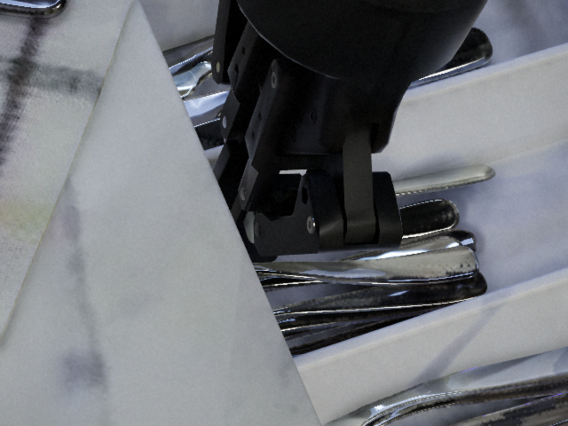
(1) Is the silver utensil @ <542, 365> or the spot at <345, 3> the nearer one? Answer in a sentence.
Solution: I'd say the spot at <345, 3>.
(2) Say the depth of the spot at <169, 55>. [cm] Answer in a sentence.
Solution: It's roughly 66.9cm from the lens.
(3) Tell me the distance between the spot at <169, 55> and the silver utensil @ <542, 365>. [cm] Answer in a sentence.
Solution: They're about 20.5cm apart.
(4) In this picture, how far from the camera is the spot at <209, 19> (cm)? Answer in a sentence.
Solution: Its depth is about 66.9cm.
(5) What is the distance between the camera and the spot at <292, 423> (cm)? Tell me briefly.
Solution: About 40.2cm.
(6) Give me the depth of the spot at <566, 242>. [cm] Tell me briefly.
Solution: 63.0cm, roughly.
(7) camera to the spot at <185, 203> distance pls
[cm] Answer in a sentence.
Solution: The depth is 43.6cm.
